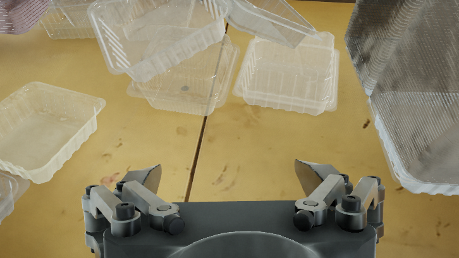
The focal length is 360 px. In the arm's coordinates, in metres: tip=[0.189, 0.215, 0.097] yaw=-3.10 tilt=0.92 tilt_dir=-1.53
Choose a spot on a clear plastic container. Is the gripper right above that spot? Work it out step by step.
Clear plastic container: pixel (147, 28)
Spot straight below the gripper: (228, 219)
Gap right in the picture ≈ -0.065 m
Gap up in the picture ≈ 0.140 m
Picture right, in the arm's axes = (cos(yaw), sin(yaw)) = (cos(-3.10), sin(-3.10)) = (-0.999, -0.042)
Picture up, in the arm's axes = (-sin(yaw), cos(yaw)) = (0.042, -0.999)
Move = gap right · picture right + gap up · picture up = -0.065 · (-0.999, -0.042) + 0.140 · (0.042, -0.999) = (0.071, -0.137) m
Target = tip + move = (0.189, 0.215) + (0.071, -0.137) = (0.260, 0.078) m
Distance to move = √(0.071² + (-0.137)²) = 0.154 m
Lined up (within 0.02 m)? 0.154 ≥ 0.02, so no
